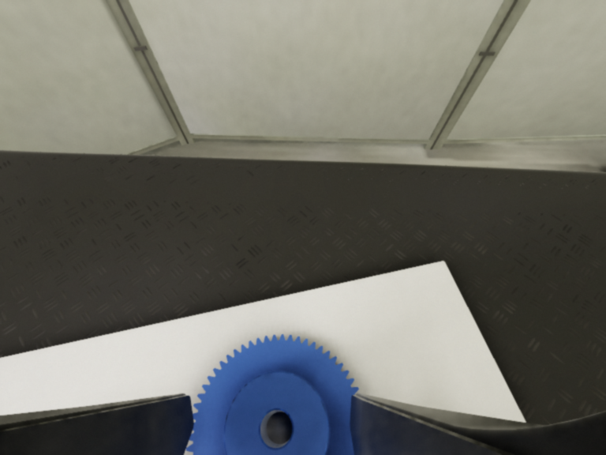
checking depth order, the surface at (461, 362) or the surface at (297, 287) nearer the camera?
The surface at (461, 362), by the look of it.
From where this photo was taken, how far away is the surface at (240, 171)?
Approximately 18.7 cm.
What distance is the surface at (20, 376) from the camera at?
Approximately 12.6 cm.
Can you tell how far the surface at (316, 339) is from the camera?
The depth is 13.3 cm.
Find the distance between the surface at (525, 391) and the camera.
The depth is 12.8 cm.
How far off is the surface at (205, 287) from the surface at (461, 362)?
Roughly 11.6 cm.
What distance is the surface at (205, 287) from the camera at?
About 15.1 cm.
